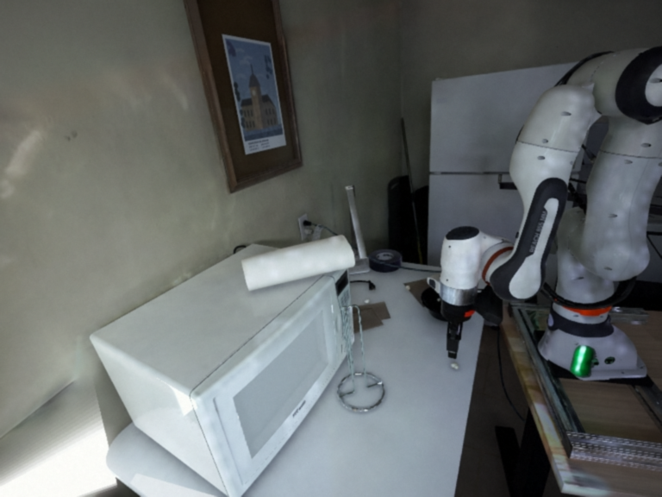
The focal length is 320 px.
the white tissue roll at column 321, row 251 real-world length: 281 mm
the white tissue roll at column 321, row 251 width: 90 mm
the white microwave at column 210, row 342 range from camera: 654 mm
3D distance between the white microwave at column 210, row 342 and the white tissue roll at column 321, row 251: 338 mm
